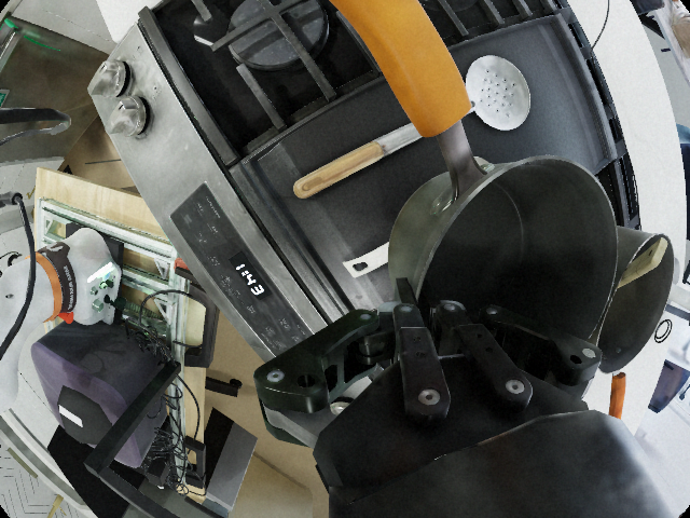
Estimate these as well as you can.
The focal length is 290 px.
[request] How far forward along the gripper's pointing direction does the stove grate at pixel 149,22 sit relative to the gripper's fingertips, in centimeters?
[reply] 12.0 cm
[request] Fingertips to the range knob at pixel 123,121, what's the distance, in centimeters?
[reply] 36.1 cm
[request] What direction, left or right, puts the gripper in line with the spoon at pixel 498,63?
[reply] Right
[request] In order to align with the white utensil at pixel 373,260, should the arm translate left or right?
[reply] Left
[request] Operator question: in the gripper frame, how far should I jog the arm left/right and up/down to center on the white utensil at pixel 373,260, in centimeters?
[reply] Left by 1.1 cm / down by 2.5 cm
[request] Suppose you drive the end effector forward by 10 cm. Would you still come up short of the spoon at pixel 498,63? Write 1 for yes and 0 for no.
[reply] 1
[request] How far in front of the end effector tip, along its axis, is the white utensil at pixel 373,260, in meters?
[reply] 0.135 m
